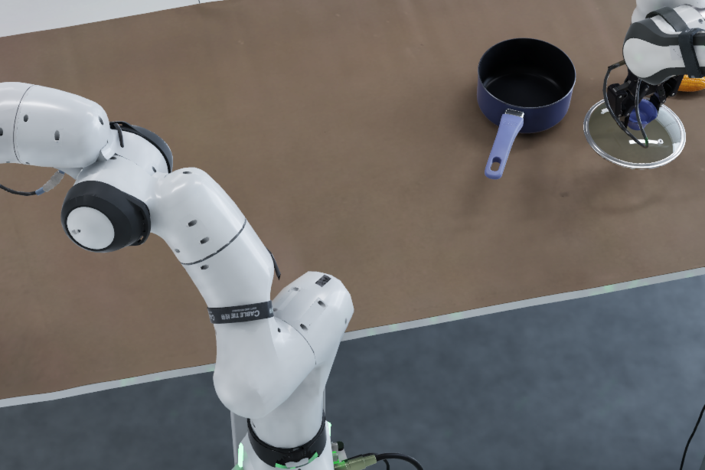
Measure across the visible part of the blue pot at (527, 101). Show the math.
Actual span ≈ 15.4 cm
Opposite edges: (479, 108), (567, 108)
Span in the image = 567 - 479 = 88 px
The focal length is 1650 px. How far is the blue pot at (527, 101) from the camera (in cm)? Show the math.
Depth = focal length · actual span / span in the image = 1650 · 15.4 / 88 = 288.8 cm
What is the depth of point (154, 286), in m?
2.701
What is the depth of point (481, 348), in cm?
352.8
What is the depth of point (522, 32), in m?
3.066
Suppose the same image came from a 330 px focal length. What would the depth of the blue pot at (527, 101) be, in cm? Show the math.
Depth = focal length · actual span / span in the image = 330 · 15.4 / 88 = 57.8 cm
